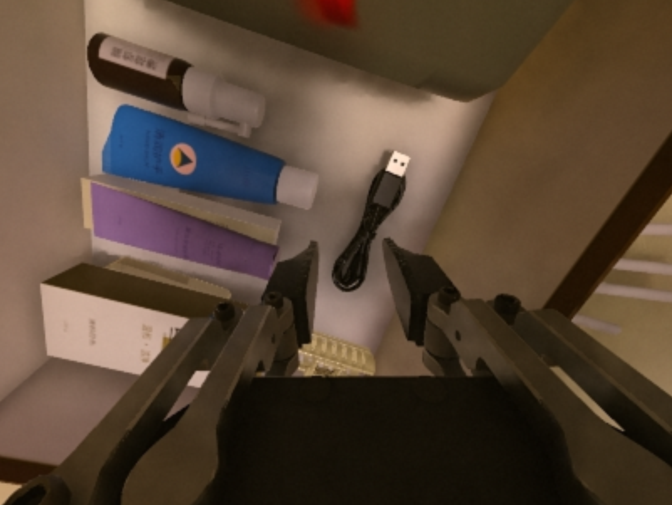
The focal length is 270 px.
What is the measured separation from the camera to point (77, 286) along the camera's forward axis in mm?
156

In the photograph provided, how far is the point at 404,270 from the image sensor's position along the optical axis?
0.093 metres

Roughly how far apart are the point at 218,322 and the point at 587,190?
0.132 m

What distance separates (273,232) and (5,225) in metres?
0.135

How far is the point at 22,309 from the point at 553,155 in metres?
0.289

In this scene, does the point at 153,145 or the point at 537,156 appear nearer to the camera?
the point at 537,156

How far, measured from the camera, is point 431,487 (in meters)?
0.036

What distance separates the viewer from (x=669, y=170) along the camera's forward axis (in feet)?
0.270

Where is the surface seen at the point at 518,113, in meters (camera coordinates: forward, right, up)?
(0.150, 0.097, 0.074)

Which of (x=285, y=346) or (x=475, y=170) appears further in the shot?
(x=475, y=170)

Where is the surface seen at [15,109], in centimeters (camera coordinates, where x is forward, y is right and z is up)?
(12.1, -15.3, 6.8)

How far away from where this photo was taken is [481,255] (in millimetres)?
147

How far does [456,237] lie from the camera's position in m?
0.174

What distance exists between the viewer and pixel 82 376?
17.7cm

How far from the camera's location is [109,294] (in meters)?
0.159

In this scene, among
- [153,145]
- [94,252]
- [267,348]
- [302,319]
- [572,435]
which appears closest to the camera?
[572,435]

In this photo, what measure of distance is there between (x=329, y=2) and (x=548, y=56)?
4.75 inches

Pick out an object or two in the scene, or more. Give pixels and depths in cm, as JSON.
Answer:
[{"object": "brown spray bottle", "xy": [144, 62], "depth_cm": 13.6}, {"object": "blue hand cream tube", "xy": [210, 165], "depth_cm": 15.8}, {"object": "black usb cable", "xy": [379, 192], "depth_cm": 17.2}, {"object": "purple cream tube", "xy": [176, 230], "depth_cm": 15.6}, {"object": "narrow white carton", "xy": [257, 222], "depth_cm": 17.6}]
